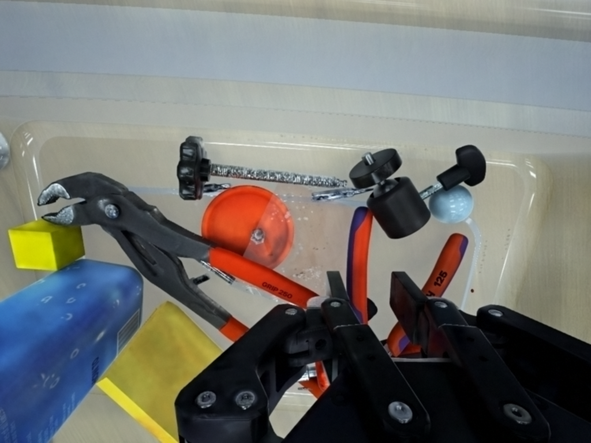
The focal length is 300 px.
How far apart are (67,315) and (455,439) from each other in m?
0.174

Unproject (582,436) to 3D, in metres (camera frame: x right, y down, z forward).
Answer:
(0.064, 0.048, 0.067)

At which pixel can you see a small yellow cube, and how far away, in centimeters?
(38, 249), 18.2 centimeters

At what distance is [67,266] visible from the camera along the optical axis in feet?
0.631

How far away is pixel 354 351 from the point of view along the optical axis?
86 millimetres

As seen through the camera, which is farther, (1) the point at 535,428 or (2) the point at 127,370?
(2) the point at 127,370

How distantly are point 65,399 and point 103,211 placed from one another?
10.1 cm

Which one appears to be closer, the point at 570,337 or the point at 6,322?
the point at 570,337

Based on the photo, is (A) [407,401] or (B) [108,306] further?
(B) [108,306]

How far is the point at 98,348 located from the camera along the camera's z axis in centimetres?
16.5

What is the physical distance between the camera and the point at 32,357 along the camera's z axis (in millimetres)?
127

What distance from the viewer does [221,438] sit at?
7.1 centimetres

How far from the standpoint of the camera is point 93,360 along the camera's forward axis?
0.162m

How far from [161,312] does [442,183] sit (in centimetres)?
19.6

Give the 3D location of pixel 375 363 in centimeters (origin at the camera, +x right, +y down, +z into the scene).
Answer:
(2.2, 3.9, 8.1)

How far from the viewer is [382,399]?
0.070m

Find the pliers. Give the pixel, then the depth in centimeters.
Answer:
(112,198), 18.0 centimeters

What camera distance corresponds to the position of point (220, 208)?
0.637 ft
